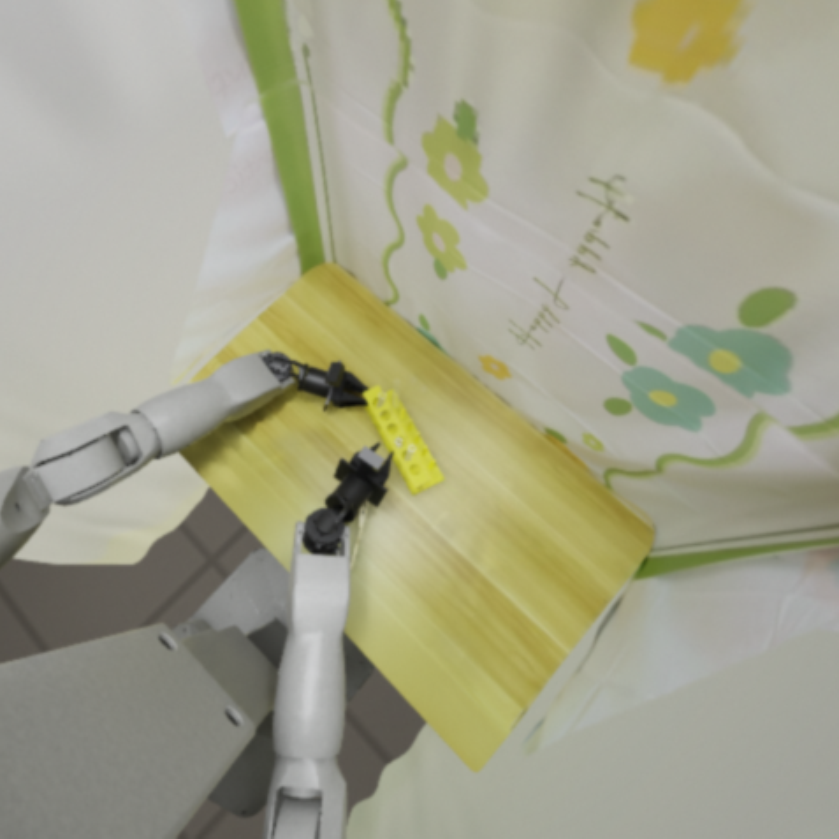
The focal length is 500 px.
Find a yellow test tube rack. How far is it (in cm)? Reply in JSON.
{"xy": [421, 475], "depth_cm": 100.3}
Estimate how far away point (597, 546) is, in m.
1.036
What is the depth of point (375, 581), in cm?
103.5
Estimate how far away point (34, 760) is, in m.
0.330
